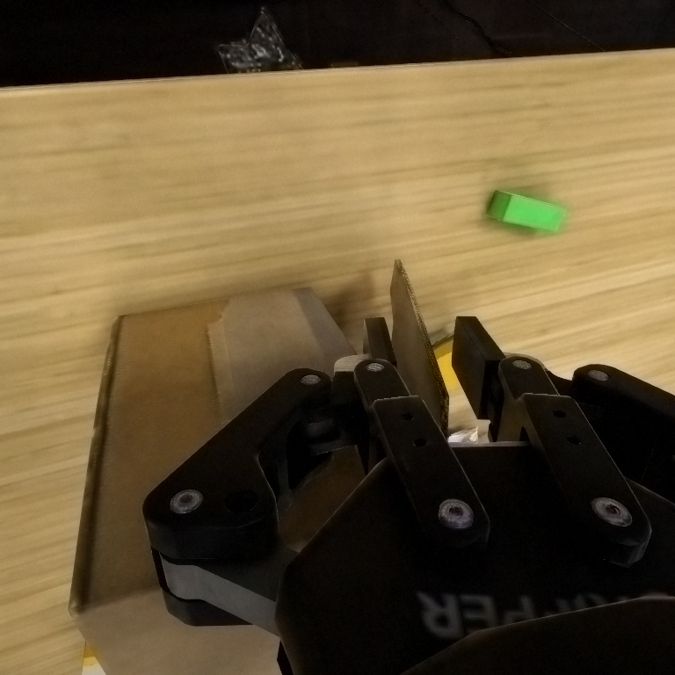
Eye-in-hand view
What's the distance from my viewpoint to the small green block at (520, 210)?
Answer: 273 millimeters
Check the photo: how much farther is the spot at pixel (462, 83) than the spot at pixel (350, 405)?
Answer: 119 millimeters
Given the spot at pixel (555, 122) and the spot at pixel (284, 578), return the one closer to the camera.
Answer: The spot at pixel (284, 578)
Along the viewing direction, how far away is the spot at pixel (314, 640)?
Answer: 62 millimeters
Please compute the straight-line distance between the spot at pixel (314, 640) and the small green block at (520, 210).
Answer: 268 millimeters
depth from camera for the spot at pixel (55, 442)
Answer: 260 millimeters
